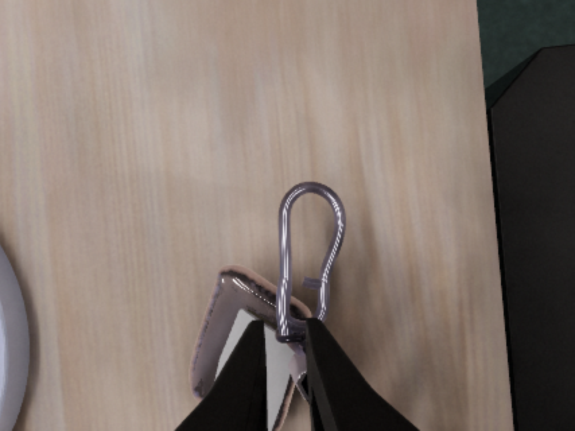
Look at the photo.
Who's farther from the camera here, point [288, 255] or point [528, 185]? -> I'd go with point [528, 185].
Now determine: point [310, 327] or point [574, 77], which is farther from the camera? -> Point [574, 77] is further away.
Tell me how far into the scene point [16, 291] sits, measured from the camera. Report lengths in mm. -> It's roughly 197 mm from the lens.
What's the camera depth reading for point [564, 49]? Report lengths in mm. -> Close to 514 mm.
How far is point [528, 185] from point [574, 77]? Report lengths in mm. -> About 128 mm.
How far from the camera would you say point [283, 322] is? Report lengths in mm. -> Looks like 138 mm.
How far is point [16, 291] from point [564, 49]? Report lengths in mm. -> My estimate is 572 mm.
